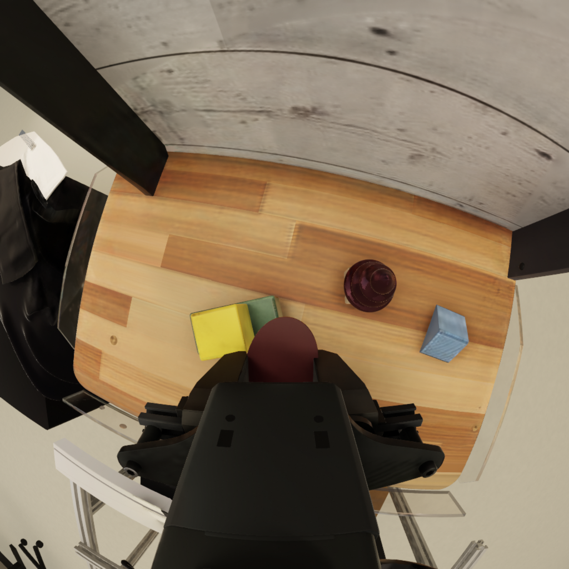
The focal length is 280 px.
### how far the blue block at 447,330 from the dark red tiered cone at 366,294
Reply in plain English.
The distance from the blue block at 447,330 to the dark red tiered cone at 366,294 is 8.5cm.

### I want the one farther from the camera, pixel 392,480 or pixel 250,169. Reply in plain English.
Between pixel 392,480 and pixel 250,169, the more distant from the lens is pixel 250,169.

### What distance separates pixel 289,370 from pixel 88,368? Reply in plain English.
The vector from pixel 289,370 to pixel 88,368 has a length of 22.7cm.

### How much distance lies between pixel 143,344 and pixel 427,438, point to point? Reply in plain English.
Going straight from pixel 143,344 to pixel 427,438 covers 25.6cm.

### I need to know which is nearer the camera, pixel 289,370 or the blue block at 447,330. Reply in plain English.
Weighing pixel 289,370 against the blue block at 447,330 for camera distance, the nearer is pixel 289,370.

### Under 9cm from the camera, the dark red tiered cone at 366,294? True or false?
False.

### Length of the straight line joining pixel 250,169 and pixel 392,480? Reply in plain English.
Between pixel 250,169 and pixel 392,480, the distance is 22.8cm.

